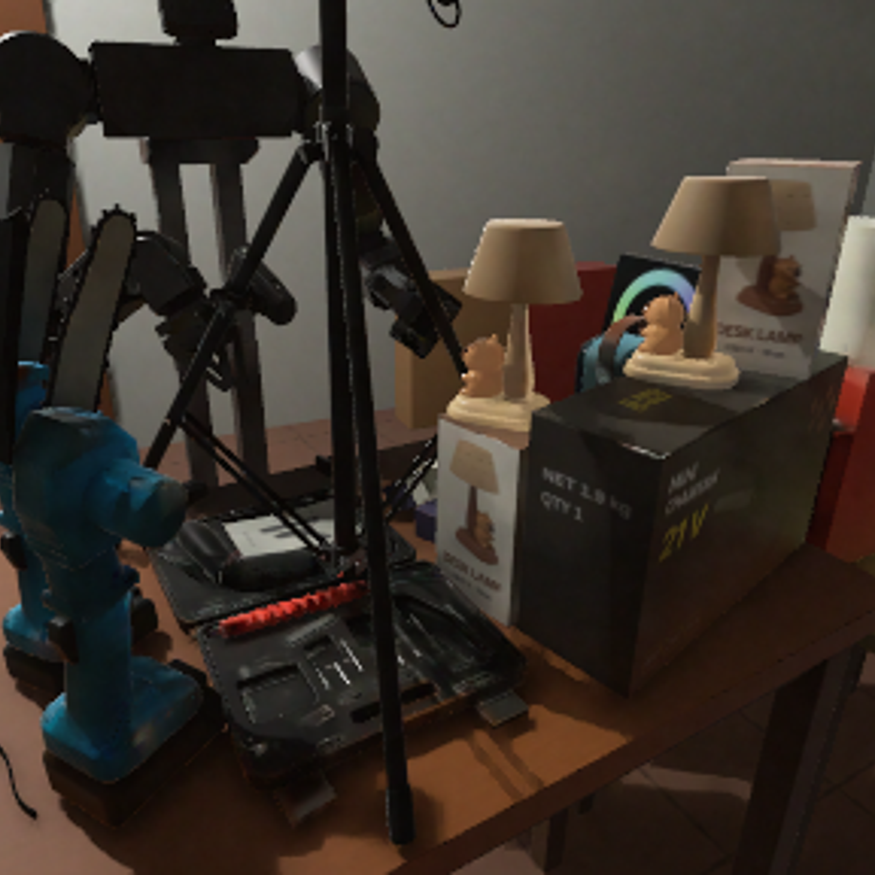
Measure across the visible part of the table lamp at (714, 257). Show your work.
True size ≈ 17.6 cm
Edges: (684, 385), (733, 176)
Size in pixels = √((733 − 684)² + (385 − 176)²) = 215 px
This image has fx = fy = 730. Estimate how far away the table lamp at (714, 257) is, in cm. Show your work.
Depth = focal length × true size ÷ size in pixels = 730 × 17.6 ÷ 215 = 59.8 cm
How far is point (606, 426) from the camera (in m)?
0.564
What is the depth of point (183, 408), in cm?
70.6
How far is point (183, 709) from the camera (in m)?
0.514
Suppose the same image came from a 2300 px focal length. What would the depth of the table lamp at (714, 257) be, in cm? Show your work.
Depth = focal length × true size ÷ size in pixels = 2300 × 17.6 ÷ 215 = 188.3 cm
